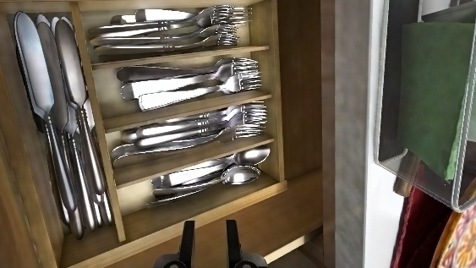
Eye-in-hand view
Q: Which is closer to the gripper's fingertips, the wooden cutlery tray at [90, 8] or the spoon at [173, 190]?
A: The spoon
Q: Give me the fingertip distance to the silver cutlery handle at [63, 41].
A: 233 millimetres
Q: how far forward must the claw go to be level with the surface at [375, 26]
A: 66 millimetres
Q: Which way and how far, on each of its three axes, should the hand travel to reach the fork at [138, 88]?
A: Left: 91 millimetres, up: 80 millimetres, forward: 167 millimetres
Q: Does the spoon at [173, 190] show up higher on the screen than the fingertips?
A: Yes
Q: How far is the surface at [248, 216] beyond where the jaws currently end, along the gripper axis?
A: 224 millimetres
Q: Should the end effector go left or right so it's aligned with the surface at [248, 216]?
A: Right
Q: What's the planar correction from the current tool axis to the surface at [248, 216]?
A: Right: 59 millimetres, down: 127 millimetres
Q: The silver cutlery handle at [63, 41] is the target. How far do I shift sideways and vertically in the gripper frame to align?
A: Left: 152 millimetres, up: 132 millimetres
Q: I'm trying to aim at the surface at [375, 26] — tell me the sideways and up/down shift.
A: Right: 136 millimetres, up: 139 millimetres
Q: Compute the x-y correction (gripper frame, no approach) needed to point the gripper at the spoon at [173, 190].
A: Left: 51 millimetres, down: 60 millimetres
